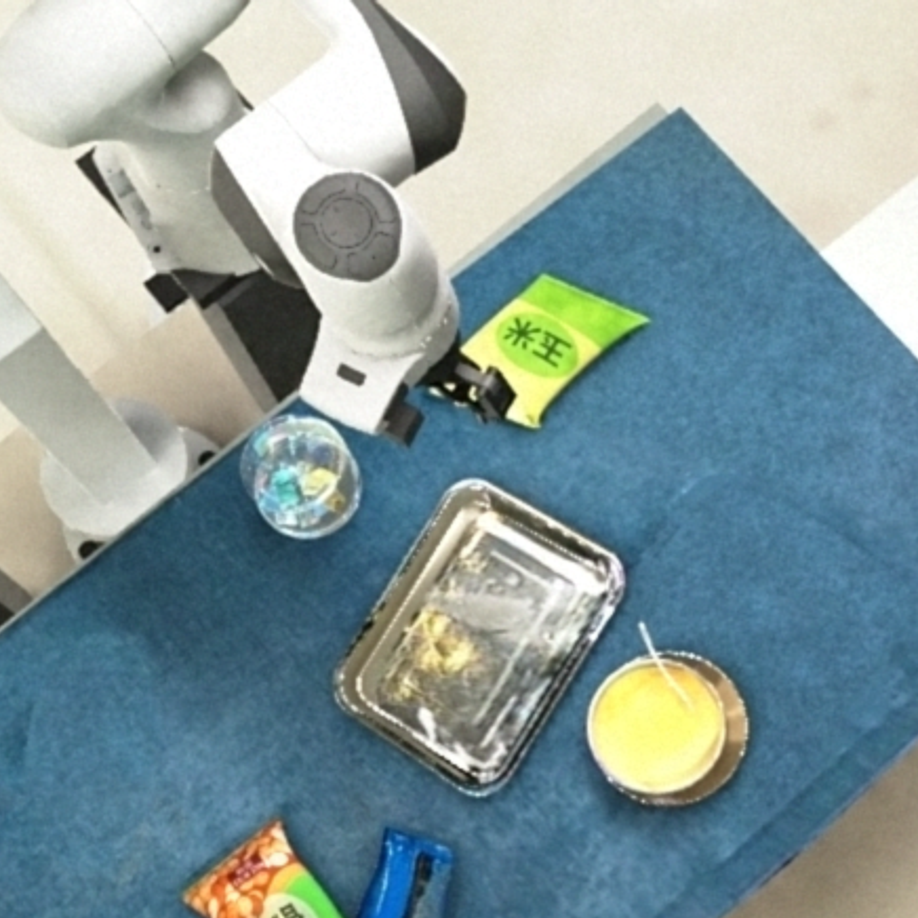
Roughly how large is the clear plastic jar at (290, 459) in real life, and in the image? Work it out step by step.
Actual size ≈ 11.1 cm
Edges: (266, 423), (333, 524)
Size in pixels = √((333 − 266)² + (524 − 423)²) = 121 px
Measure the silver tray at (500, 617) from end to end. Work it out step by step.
Actual size ≈ 25.6 cm
Edges: (405, 751), (551, 516)
Size in pixels = √((551 − 405)² + (751 − 516)²) = 277 px
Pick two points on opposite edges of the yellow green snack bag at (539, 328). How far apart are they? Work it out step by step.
Actual size ≈ 9.6 cm
Edges: (513, 301), (578, 370)
Size in pixels = √((578 − 513)² + (370 − 301)²) = 95 px
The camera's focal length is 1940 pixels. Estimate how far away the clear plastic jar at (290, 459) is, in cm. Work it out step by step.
Distance from the camera = focal length × actual size / size in pixels = 1940 × 11.1 / 121 = 178.0 cm
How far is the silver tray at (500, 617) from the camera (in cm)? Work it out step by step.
Distance from the camera = focal length × actual size / size in pixels = 1940 × 25.6 / 277 = 179.3 cm
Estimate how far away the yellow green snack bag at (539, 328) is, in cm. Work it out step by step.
Distance from the camera = focal length × actual size / size in pixels = 1940 × 9.6 / 95 = 196.0 cm
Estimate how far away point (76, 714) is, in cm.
178.9
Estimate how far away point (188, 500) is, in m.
1.843
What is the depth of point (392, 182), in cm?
131.2
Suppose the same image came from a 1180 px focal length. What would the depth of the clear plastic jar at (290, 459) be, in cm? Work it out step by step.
Distance from the camera = focal length × actual size / size in pixels = 1180 × 11.1 / 121 = 108.2 cm
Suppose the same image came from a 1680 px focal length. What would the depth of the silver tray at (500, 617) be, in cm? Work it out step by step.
Distance from the camera = focal length × actual size / size in pixels = 1680 × 25.6 / 277 = 155.3 cm
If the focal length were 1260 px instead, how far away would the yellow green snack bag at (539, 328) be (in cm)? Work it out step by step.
Distance from the camera = focal length × actual size / size in pixels = 1260 × 9.6 / 95 = 127.3 cm
